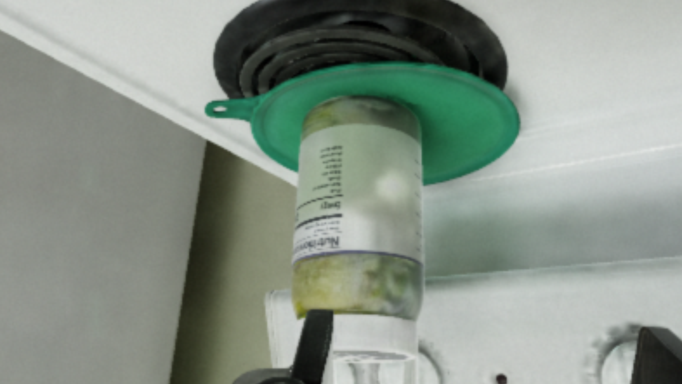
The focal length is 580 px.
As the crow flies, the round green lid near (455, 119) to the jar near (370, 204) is 4 in.
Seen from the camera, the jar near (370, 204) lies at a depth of 13 in.
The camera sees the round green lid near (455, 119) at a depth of 16 in.
